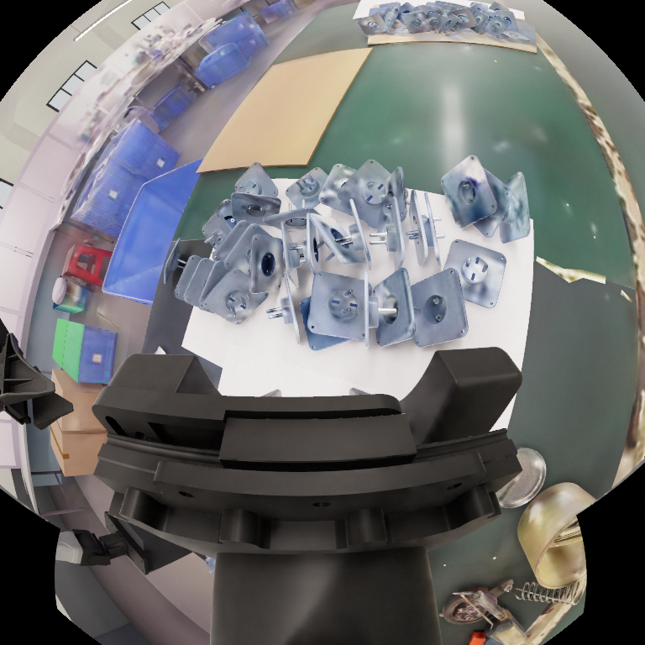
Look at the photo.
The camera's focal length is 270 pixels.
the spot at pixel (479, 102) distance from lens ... 277 millimeters
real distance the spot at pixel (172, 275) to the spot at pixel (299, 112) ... 394 millimeters
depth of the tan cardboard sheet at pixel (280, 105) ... 434 millimeters
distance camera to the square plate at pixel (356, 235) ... 252 millimeters
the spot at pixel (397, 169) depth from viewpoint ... 243 millimeters
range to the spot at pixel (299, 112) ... 404 millimeters
